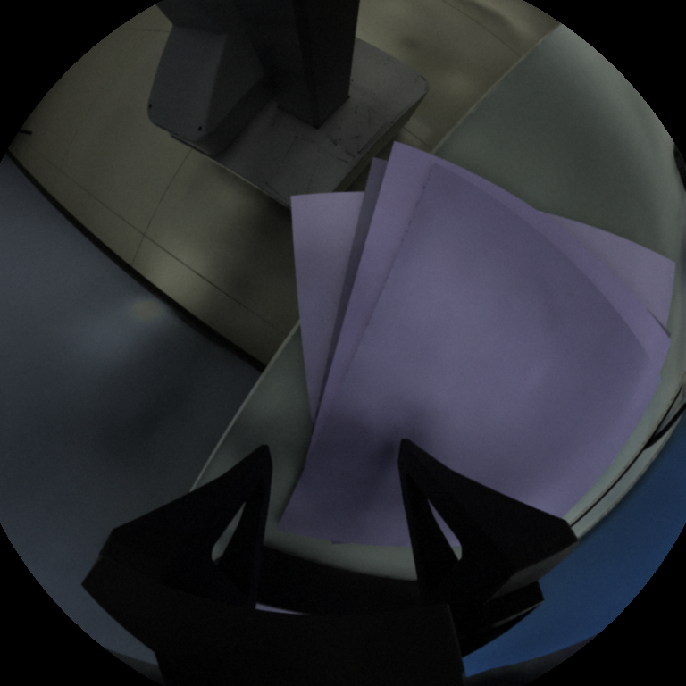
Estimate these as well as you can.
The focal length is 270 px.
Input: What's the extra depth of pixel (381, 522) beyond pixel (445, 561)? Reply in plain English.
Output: 0.073 m more distance.
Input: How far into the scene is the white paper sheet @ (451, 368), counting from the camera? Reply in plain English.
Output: That's 0.102 m.
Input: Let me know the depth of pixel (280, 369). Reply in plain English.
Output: That's 0.107 m.
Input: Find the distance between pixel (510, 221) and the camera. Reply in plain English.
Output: 0.082 m or so.
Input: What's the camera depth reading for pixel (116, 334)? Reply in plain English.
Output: Around 0.526 m.
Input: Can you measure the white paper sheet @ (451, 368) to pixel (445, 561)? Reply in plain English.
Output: About 0.075 m apart.
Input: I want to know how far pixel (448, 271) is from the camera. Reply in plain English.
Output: Pixel (448, 271) sits about 0.088 m away.
